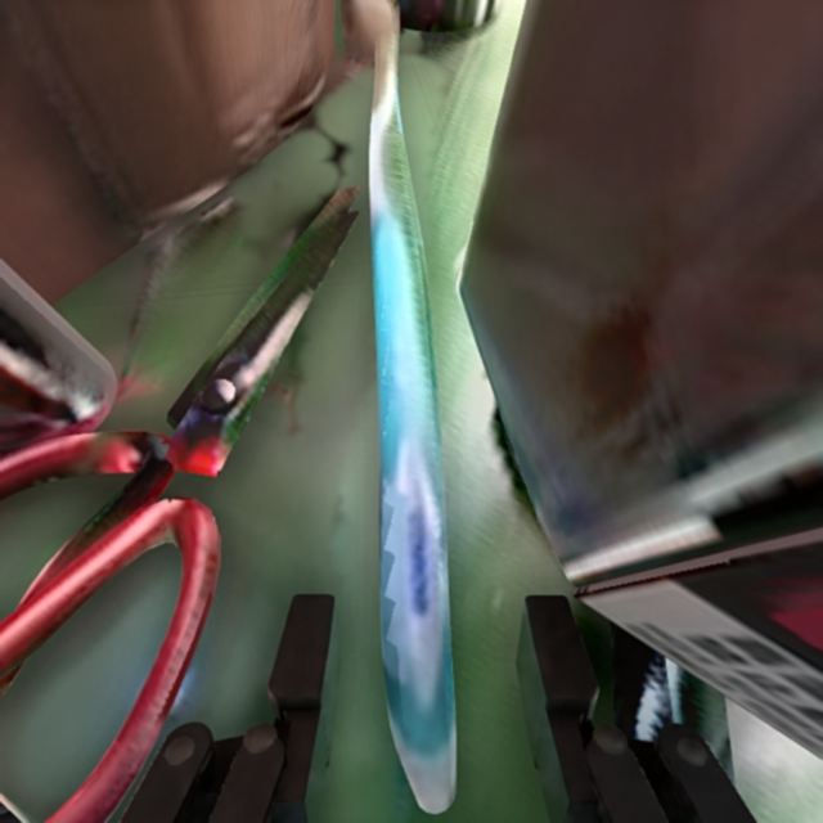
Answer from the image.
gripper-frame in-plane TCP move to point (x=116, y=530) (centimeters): left 5.6 and up 1.6
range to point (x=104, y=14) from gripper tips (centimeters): 12.2
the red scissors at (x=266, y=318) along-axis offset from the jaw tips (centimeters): 5.1
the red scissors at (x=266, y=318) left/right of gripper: left
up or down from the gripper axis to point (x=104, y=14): up
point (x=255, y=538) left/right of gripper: left
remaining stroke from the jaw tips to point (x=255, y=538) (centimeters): 2.0
